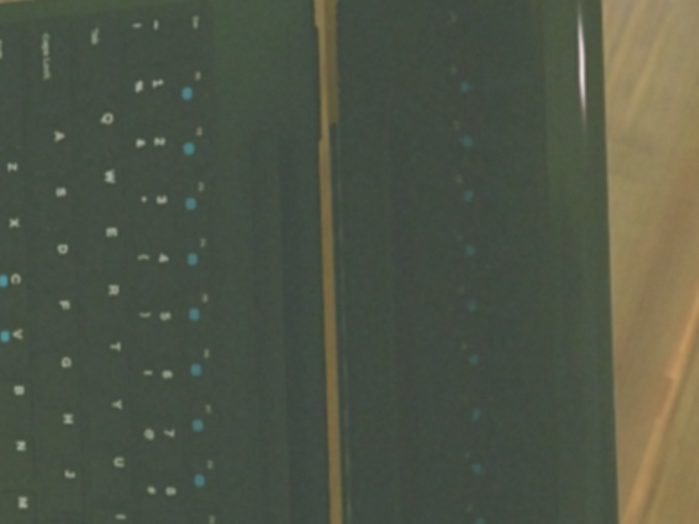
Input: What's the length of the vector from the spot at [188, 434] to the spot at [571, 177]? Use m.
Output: About 0.211 m.
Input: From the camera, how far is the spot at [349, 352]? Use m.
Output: About 0.243 m.
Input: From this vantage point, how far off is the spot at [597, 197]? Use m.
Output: About 0.087 m.
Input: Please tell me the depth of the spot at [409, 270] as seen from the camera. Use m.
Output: About 0.154 m.
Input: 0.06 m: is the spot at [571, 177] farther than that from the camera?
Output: Yep.
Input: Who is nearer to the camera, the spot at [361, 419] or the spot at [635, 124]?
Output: The spot at [361, 419].
